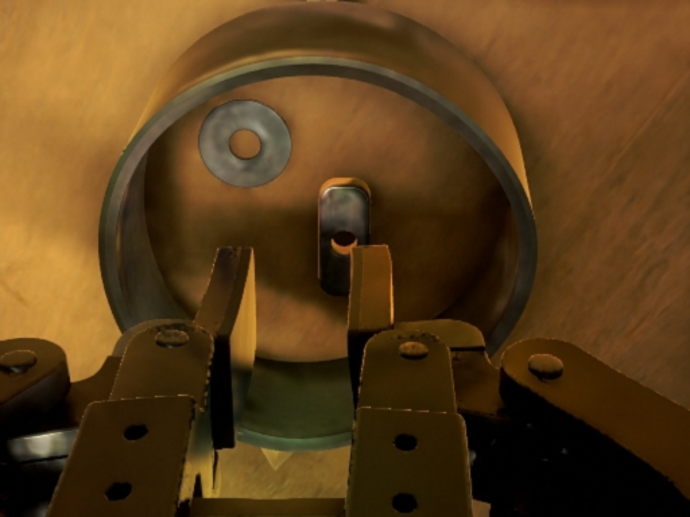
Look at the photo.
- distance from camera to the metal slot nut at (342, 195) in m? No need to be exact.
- ~0.17m
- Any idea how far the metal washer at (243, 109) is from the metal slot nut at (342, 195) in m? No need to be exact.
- ~0.03m
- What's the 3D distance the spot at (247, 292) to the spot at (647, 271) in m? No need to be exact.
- ~0.09m
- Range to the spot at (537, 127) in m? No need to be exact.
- ~0.17m
